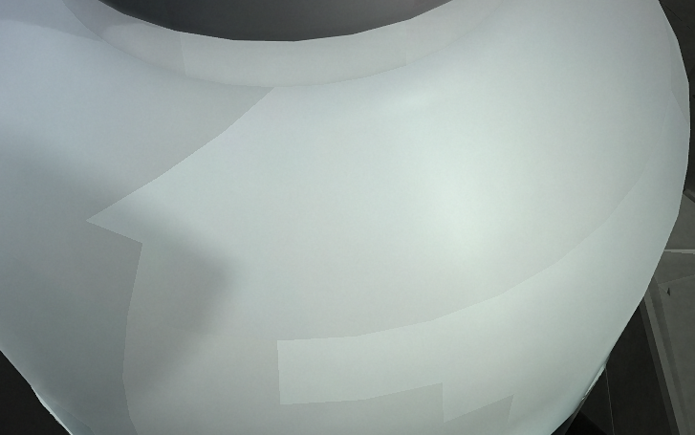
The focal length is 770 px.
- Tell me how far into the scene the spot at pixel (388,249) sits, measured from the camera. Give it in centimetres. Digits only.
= 3.4
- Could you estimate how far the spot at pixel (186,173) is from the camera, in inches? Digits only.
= 1.4
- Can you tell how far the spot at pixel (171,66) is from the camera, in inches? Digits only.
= 1.4
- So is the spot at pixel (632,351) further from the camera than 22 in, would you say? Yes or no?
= No
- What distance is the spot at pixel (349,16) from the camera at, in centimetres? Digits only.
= 3.1
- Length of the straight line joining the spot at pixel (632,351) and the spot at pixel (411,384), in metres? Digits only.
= 0.408
